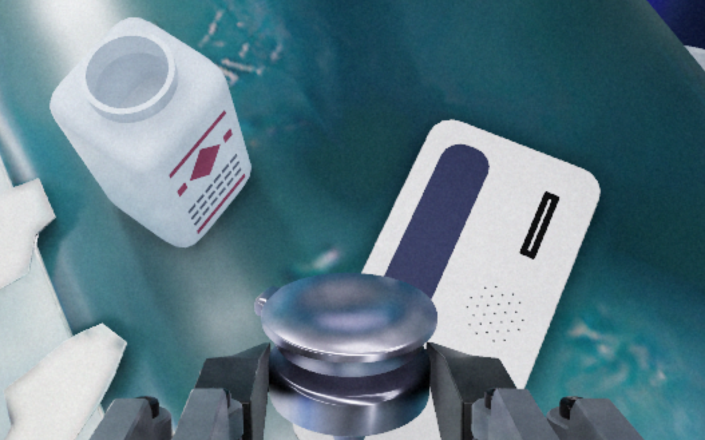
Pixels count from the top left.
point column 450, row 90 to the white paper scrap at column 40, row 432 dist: 238 millimeters.
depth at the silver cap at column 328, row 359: 202 millimeters.
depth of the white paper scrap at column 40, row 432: 366 millimeters.
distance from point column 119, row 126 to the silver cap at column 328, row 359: 158 millimeters.
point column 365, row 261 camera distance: 401 millimeters.
